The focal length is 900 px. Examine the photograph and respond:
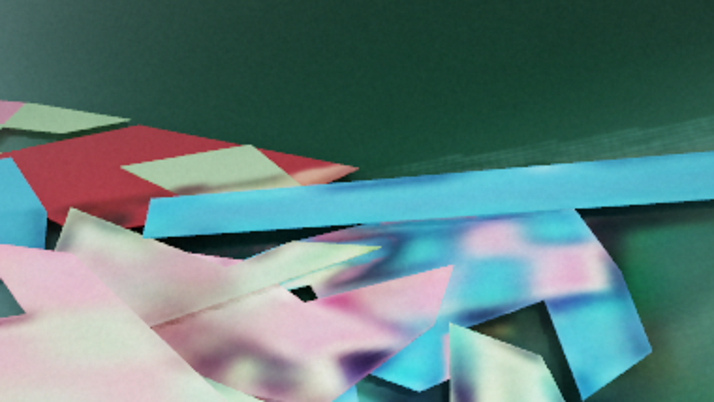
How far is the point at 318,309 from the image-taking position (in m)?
0.214

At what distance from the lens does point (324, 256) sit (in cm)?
23.3

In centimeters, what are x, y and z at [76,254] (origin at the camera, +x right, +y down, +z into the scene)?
(-7.9, 1.5, 25.8)

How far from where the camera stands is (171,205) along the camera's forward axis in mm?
269

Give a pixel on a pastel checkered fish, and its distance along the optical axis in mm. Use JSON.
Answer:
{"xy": [555, 263], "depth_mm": 209}

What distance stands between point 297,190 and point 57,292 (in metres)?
0.070

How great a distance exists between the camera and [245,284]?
8.98 inches

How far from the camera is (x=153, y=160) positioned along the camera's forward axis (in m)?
0.313

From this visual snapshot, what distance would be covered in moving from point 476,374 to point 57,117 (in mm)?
257

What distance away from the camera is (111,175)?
12.17 inches

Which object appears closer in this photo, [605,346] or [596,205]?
[605,346]

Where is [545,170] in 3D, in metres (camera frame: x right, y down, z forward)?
(0.051, -0.008, 0.242)

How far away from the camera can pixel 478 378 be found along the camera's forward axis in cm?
18.2

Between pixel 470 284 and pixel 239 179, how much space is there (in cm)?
10.0

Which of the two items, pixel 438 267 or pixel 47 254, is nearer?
pixel 438 267

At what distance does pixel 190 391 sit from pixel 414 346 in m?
0.049

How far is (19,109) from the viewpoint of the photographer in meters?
0.401

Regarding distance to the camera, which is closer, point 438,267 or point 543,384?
point 543,384
